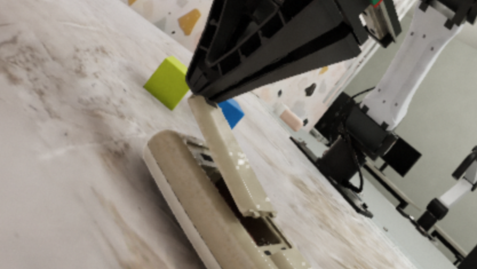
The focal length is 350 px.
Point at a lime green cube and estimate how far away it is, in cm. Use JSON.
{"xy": [169, 85], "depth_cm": 25.7}
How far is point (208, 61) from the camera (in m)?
0.164
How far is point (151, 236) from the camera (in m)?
0.117
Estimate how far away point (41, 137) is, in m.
0.113
